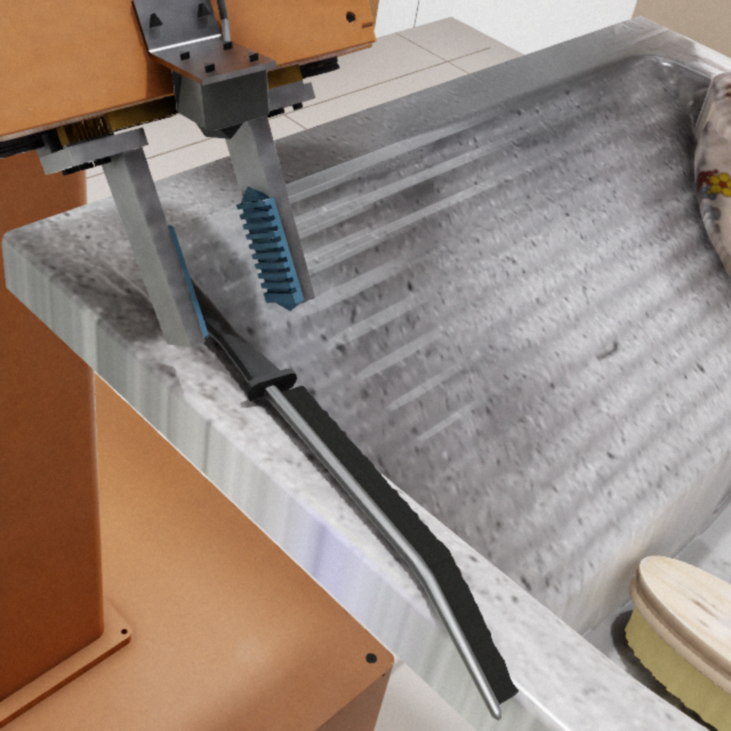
1. What is the direct line distance between pixel (181, 644) and pixel (640, 367)?
a) 31.8 cm
b) 15.6 cm
c) 64.9 cm
d) 7.6 cm
c)
2. camera to pixel (181, 644) distance pls
a) 23.7 cm
b) 103.9 cm
c) 11.3 cm
d) 49.6 cm
b)
3. How far apart, point to point, are pixel (145, 591) and pixel (707, 667)?
a) 677.8 cm
b) 72.3 cm
c) 321.5 cm
d) 152.5 cm
b)
4. what is distance of pixel (707, 667) to the camera
a) 48.3 cm
b) 82.4 cm
a)
5. Give the depth of pixel (481, 600) relative to the camera.
a) 33.0 cm
b) 63.0 cm
a)
6. From where the camera sits, does pixel (478, 576) lie nearer than pixel (145, 591)?
a) Yes
b) No
a)
